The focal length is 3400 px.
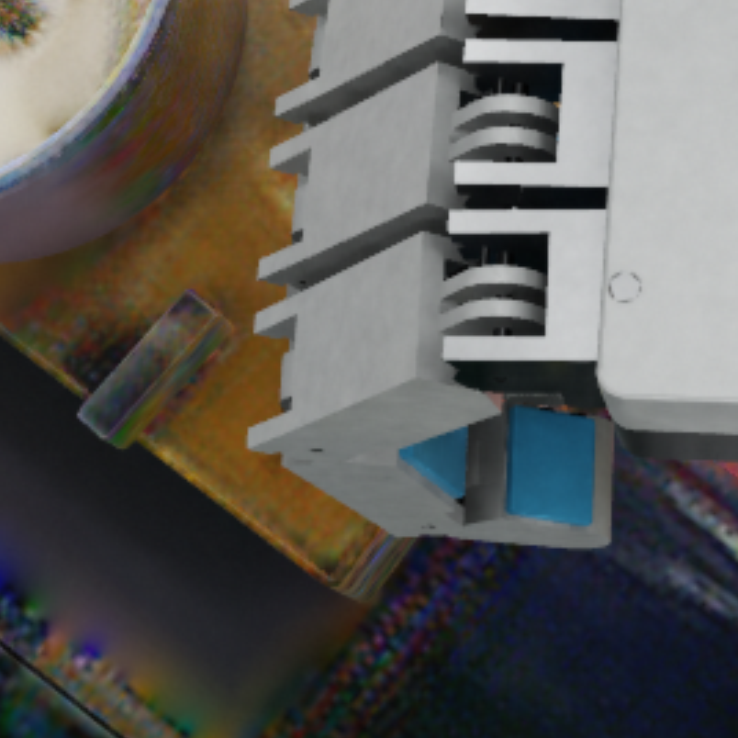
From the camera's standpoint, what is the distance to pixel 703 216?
1.853 ft

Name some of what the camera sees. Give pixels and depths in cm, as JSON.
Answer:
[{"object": "small grey block", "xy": [150, 367], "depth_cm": 75.5}]

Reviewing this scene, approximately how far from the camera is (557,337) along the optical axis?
1.853 ft

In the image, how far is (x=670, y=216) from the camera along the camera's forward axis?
0.566 meters

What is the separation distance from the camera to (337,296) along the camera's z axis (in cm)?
60.9

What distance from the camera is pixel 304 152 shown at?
63.4cm

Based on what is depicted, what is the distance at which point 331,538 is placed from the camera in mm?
768

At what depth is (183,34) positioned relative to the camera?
713mm

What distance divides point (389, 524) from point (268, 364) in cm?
10.6

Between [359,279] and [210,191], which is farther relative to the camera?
[210,191]

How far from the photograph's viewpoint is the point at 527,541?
688 mm

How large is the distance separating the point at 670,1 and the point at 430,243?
58 mm

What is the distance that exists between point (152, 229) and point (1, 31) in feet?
0.245

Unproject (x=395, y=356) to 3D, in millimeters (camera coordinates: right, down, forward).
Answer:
(4, -2, 586)

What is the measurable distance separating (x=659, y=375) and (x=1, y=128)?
0.210 m

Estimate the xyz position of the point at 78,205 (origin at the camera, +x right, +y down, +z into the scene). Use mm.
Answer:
(-63, -36, 739)
